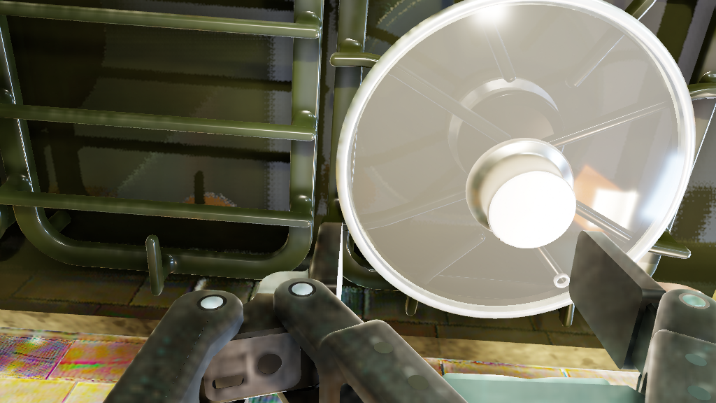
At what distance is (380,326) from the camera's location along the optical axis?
0.323ft

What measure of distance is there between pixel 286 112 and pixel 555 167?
0.574 feet

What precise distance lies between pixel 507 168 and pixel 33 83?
0.305 metres

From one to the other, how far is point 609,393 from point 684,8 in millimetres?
320

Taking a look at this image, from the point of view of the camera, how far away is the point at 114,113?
12.40 inches

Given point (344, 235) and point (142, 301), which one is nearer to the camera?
point (344, 235)

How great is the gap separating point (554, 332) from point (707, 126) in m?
0.191

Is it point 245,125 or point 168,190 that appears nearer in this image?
point 245,125

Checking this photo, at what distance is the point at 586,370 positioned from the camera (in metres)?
0.454

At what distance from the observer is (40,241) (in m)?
0.377

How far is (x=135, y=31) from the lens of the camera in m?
0.346

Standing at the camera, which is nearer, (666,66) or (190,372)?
(190,372)

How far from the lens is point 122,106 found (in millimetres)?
367

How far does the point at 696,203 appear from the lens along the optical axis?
1.269ft

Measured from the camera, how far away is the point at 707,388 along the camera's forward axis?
3.33 inches

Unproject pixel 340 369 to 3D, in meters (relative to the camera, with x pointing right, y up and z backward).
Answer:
(-0.003, -0.028, -0.093)

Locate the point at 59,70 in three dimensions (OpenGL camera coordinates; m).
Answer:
(-0.193, 0.085, -0.357)
